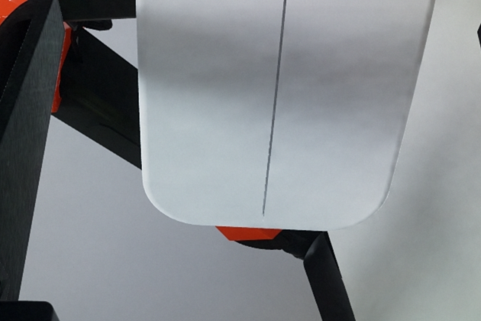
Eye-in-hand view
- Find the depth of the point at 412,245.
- 44.1 cm.
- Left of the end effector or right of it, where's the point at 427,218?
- Right.
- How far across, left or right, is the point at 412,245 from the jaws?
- Right 13.5 cm.
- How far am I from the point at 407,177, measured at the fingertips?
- 38.6 cm.
